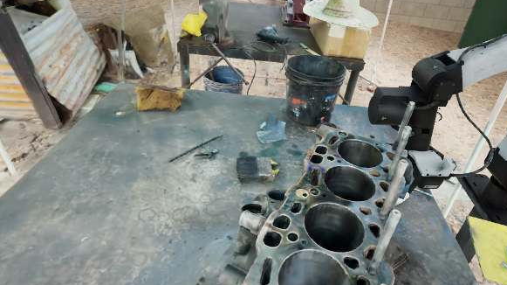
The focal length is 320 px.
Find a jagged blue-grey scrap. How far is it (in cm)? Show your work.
Location: (269, 132)
Opposite edges: (260, 129), (285, 124)
Size in pixels = sqrt((285 - 260)**2 + (129 - 124)**2) = 25 px
Physical size ~ 8.3 cm
Depth = focal length * physical size / size in pixels = 320 * 8.3 / 25 = 106.2 cm
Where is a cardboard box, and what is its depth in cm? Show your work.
Location: (323, 31)
Opposite edges: (334, 55), (340, 25)
Size in pixels = sqrt((340 - 334)**2 + (55 - 25)**2) = 31 px
Physical size ~ 15.1 cm
Depth = focal length * physical size / size in pixels = 320 * 15.1 / 31 = 155.9 cm
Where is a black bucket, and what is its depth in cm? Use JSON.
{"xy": [304, 95], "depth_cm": 95.9}
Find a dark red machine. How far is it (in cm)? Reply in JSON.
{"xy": [290, 21], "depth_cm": 204.1}
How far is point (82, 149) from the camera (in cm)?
83.3
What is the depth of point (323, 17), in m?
1.626
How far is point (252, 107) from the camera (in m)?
1.098
